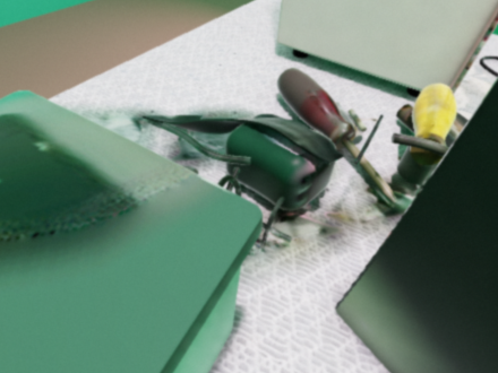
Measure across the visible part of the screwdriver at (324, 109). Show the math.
Actual size ≈ 2.5 cm
Edge pixels: (309, 125), (333, 101)
Size in the image = sqrt((333 - 309)^2 + (125 - 101)^2) = 34 px
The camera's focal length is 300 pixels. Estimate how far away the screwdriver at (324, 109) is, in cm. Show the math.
Depth = focal length * actual size / size in the image = 300 * 2.5 / 34 = 22.1 cm
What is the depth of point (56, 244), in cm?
6.5
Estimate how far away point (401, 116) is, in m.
0.247
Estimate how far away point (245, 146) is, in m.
0.161
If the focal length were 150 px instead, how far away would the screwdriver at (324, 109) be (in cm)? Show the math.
Depth = focal length * actual size / size in the image = 150 * 2.5 / 34 = 11.0 cm
